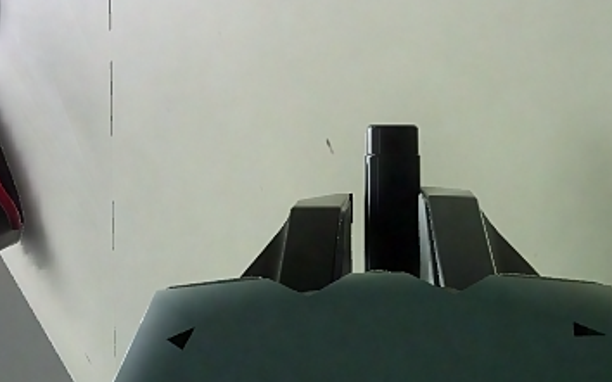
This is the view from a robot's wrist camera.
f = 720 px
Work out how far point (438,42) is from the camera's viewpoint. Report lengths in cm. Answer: 14.9
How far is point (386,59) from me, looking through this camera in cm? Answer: 16.5
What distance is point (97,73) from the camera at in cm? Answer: 33.5
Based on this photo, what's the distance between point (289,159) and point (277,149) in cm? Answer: 0.6
